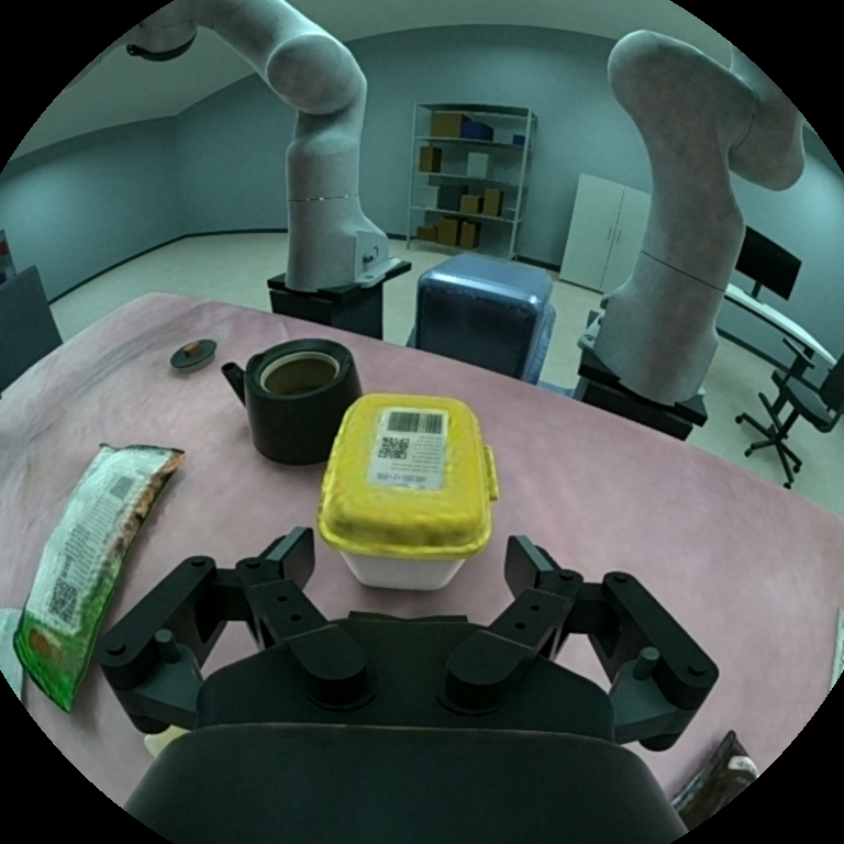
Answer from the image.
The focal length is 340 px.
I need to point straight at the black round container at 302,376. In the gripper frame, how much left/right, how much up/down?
3.8 inches left, 3.5 inches up
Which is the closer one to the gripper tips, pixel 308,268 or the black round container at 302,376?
black round container
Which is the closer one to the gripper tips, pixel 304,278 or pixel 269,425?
pixel 269,425
